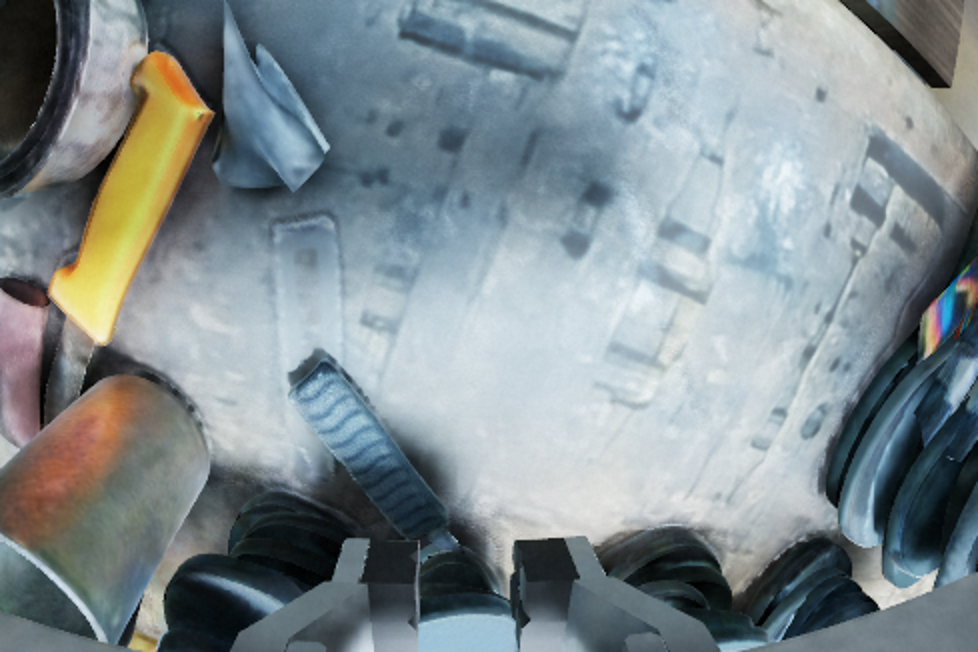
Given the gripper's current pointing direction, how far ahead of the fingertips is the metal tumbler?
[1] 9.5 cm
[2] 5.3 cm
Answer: 2
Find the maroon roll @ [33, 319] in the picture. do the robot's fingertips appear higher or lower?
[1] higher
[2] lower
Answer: 2
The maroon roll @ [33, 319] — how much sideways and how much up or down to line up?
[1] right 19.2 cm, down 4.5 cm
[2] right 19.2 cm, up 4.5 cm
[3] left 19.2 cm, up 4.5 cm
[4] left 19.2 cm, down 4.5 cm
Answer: 3
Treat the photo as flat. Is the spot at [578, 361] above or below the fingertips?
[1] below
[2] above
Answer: 2
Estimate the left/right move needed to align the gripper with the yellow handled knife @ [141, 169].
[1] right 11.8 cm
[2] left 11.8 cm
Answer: 2
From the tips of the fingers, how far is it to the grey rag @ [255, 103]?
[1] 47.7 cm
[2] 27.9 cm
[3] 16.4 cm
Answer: 3
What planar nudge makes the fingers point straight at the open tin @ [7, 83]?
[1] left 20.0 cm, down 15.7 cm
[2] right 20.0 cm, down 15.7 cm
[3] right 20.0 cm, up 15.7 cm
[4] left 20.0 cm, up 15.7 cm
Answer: 4
